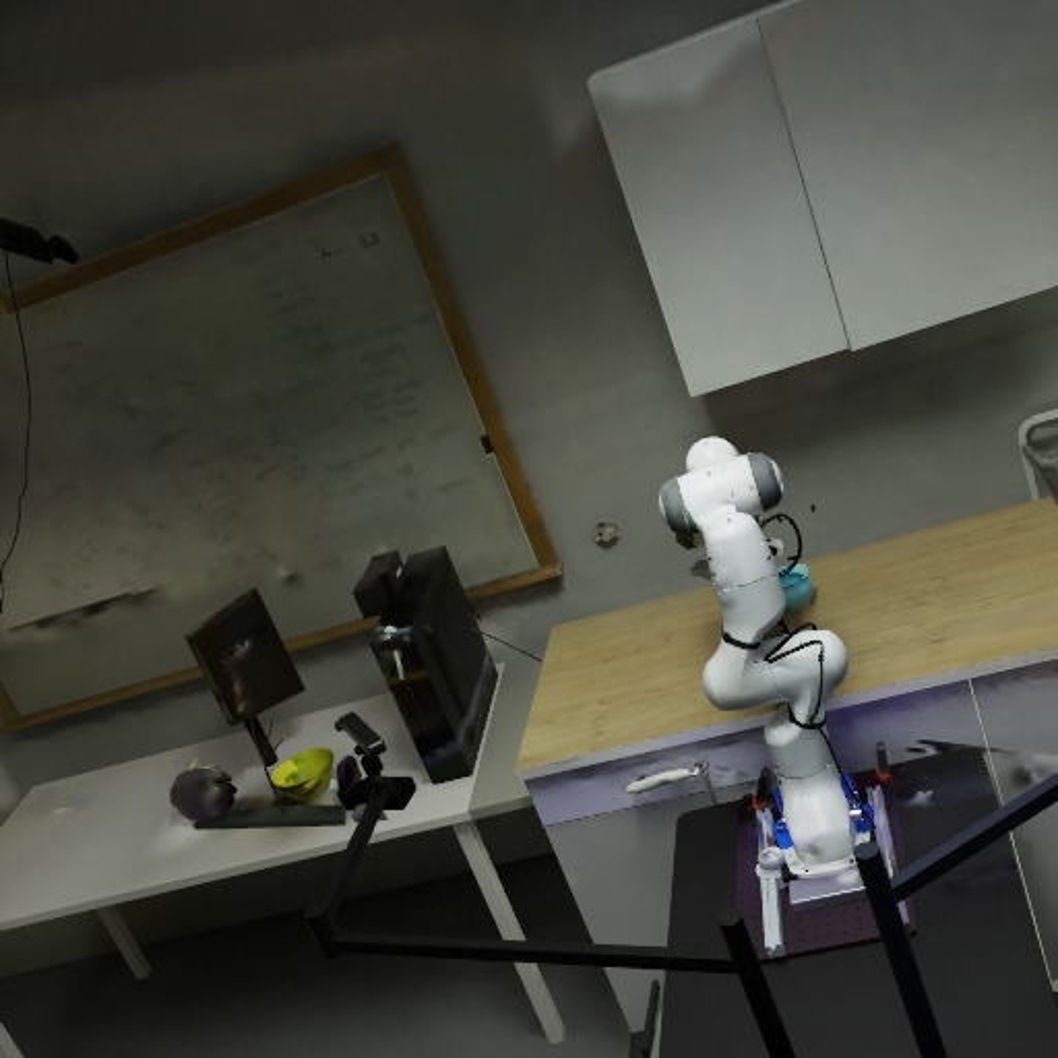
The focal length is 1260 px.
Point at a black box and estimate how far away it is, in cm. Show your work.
Location: (434, 608)
Endpoints: (402, 583), (475, 760)
Size in pixels = √((475 - 402)² + (760 - 583)²) = 191 px
Real size ≈ 47.0 cm
Depth = focal length · real size / size in pixels = 1260 · 47.0 / 191 = 310.1 cm
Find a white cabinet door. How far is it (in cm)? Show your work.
Location: (697, 213)
Endpoints: (671, 50), (773, 371)
Size in pixels = √((773 - 671)² + (371 - 50)²) = 337 px
Real size ≈ 74.8 cm
Depth = focal length · real size / size in pixels = 1260 · 74.8 / 337 = 279.7 cm
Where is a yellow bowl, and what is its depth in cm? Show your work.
Location: (310, 765)
Endpoints: (280, 789), (332, 763)
Size in pixels = √((332 - 280)² + (789 - 763)²) = 58 px
Real size ≈ 14.3 cm
Depth = focal length · real size / size in pixels = 1260 · 14.3 / 58 = 310.7 cm
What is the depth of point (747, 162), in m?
2.766
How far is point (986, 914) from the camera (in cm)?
205.3
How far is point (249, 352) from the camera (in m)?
3.384
